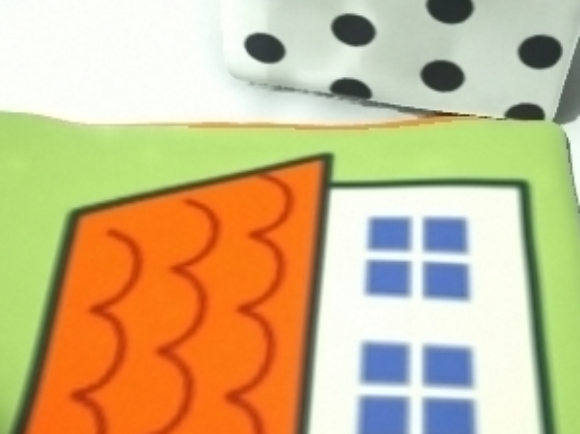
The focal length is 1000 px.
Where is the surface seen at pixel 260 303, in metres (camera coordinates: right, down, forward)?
(-0.003, 0.008, 0.096)

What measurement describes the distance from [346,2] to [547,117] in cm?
5.5

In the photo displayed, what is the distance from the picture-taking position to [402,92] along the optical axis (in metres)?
0.229

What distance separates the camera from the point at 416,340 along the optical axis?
93 mm

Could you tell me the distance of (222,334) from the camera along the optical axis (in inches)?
3.70

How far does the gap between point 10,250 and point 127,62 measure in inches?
5.79

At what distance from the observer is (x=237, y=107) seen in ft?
0.766

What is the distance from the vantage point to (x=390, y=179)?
0.348 feet

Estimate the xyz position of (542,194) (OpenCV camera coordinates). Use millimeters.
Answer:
(26, -2, 104)

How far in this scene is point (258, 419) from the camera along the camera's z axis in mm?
89

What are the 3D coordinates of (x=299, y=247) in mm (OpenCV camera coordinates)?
(1, 3, 100)

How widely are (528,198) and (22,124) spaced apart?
0.184ft

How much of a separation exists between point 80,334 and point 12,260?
11 mm

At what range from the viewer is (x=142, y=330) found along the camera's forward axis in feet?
0.310

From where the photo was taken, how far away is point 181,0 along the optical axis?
0.255 meters

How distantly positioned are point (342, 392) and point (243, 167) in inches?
1.19

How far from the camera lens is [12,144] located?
10.9cm
